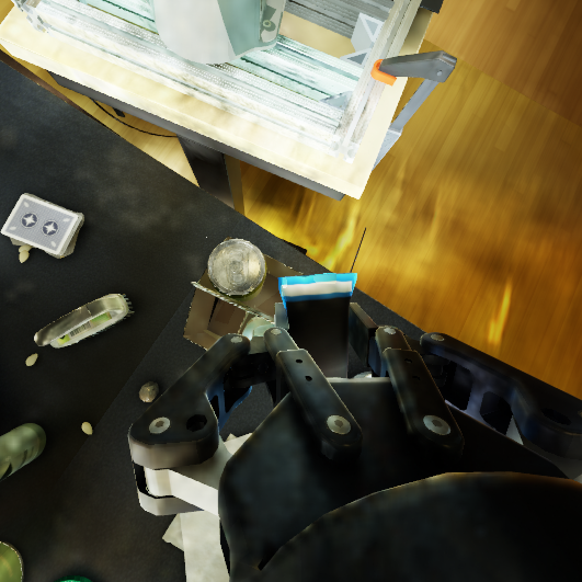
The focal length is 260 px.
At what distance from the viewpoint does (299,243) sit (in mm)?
1162

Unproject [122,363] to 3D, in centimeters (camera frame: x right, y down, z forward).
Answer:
(-24.0, 9.9, 35.6)

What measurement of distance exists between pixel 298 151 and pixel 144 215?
0.252m

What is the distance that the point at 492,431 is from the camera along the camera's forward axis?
8.1 cm

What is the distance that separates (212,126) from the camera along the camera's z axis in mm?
348

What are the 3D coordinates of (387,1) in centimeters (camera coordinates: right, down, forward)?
(13.9, -42.4, 35.4)

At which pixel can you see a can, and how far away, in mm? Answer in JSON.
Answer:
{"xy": [244, 269], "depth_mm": 244}

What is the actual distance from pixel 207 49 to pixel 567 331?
175.6 centimetres

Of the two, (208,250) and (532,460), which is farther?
(208,250)

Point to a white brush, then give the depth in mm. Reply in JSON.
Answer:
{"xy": [97, 309], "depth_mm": 297}

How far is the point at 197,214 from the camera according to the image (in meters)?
0.382

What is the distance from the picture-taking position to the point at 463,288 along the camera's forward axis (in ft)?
4.130

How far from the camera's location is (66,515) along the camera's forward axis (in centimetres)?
33.8

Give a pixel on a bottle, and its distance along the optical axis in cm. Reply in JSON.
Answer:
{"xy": [26, 440], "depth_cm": 31.1}

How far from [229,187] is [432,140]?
1.218 meters

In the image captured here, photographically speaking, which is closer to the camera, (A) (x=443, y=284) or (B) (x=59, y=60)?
(B) (x=59, y=60)

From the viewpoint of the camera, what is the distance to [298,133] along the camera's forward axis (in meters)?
0.351

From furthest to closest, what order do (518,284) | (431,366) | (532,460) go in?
1. (518,284)
2. (431,366)
3. (532,460)

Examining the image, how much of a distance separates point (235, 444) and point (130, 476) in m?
0.143

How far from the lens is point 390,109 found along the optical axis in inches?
15.38
